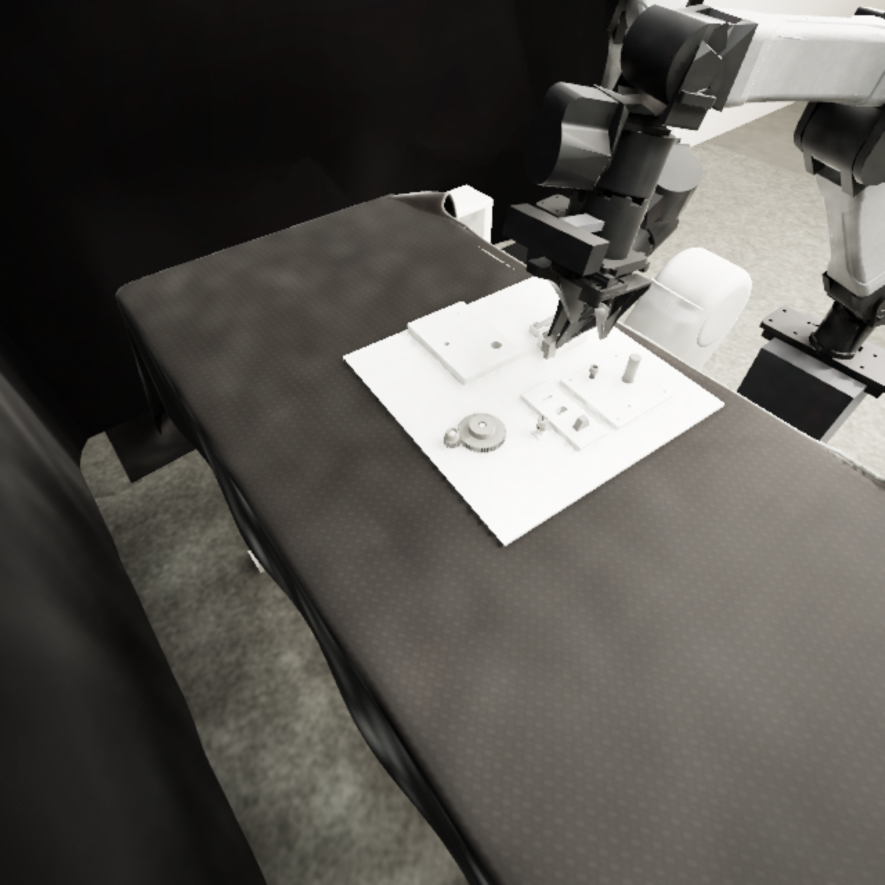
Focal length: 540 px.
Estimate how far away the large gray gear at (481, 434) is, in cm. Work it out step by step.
Real size ≈ 5.3 cm
Opposite edges: (481, 413), (481, 453)
Size in the image = 453 - 413 = 40 px
Distance = focal length × real size / size in the image = 540 × 5.3 / 40 = 71.5 cm
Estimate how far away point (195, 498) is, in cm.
159.4
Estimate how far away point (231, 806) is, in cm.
109.9
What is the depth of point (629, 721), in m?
0.482
